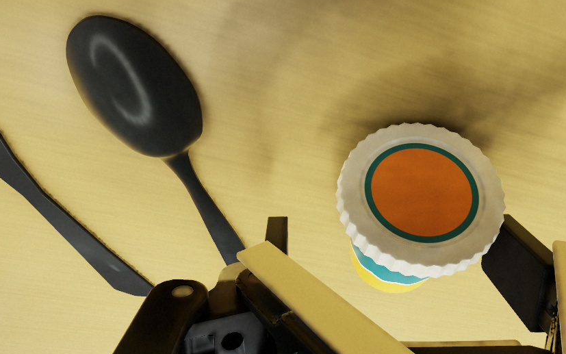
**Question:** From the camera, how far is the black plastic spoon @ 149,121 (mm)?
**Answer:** 145 millimeters

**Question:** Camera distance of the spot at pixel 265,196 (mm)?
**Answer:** 194 millimeters

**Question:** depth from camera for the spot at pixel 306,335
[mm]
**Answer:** 88 millimeters

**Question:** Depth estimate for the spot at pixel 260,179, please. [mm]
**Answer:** 185 millimeters

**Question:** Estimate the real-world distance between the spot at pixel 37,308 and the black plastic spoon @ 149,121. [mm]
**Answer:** 202 millimeters

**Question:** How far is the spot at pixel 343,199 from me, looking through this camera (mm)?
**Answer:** 144 millimeters

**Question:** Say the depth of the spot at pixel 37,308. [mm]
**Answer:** 285 millimeters

